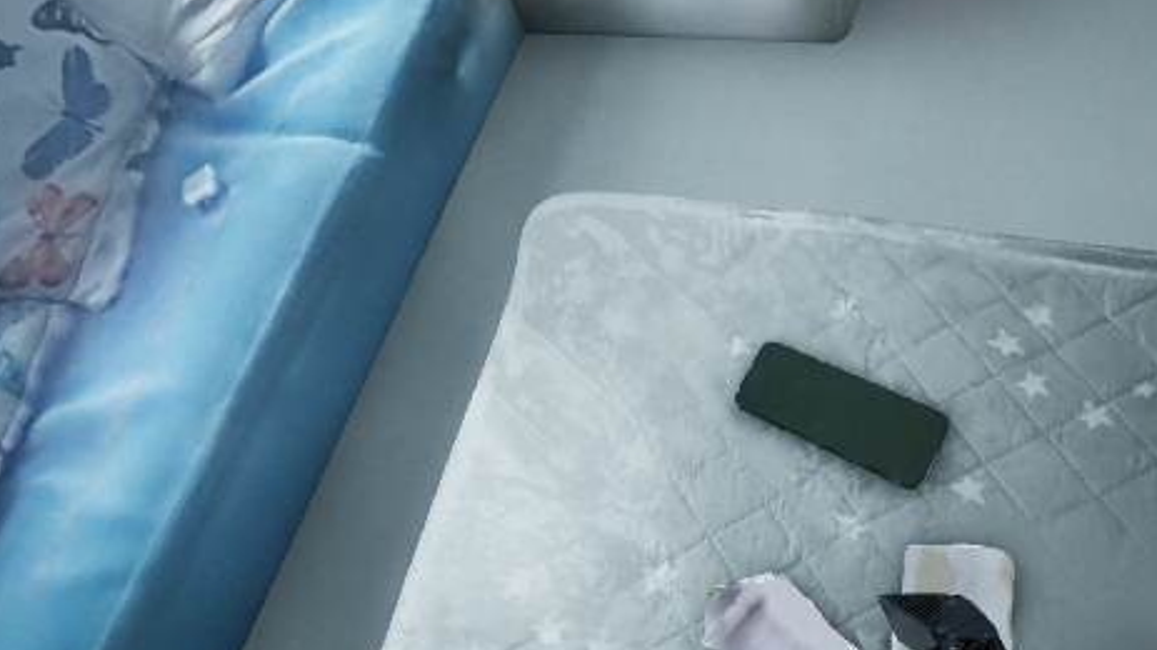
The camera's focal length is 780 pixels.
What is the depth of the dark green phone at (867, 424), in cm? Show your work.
Physical size ~ 15.6 cm
Edges: (749, 367), (934, 456)
Size in pixels = sqrt((934 - 749)**2 + (456 - 367)**2) = 205 px
Depth = focal length * physical size / size in pixels = 780 * 15.6 / 205 = 59.4 cm
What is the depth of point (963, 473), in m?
0.589
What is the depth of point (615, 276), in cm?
75.4
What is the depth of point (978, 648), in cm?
27.5
